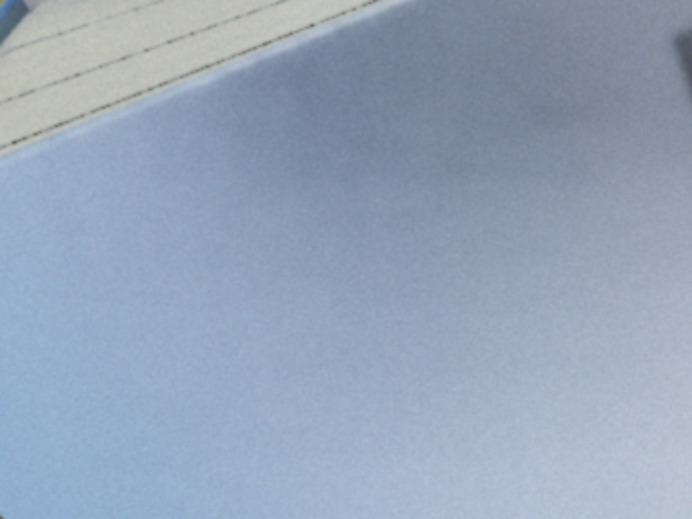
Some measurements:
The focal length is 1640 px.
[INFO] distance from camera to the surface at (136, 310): 173 mm
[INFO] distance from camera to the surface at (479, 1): 155 mm
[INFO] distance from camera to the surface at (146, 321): 174 mm
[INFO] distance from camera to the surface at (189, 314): 174 mm
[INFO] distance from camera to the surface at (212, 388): 180 mm
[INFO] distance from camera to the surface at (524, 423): 187 mm
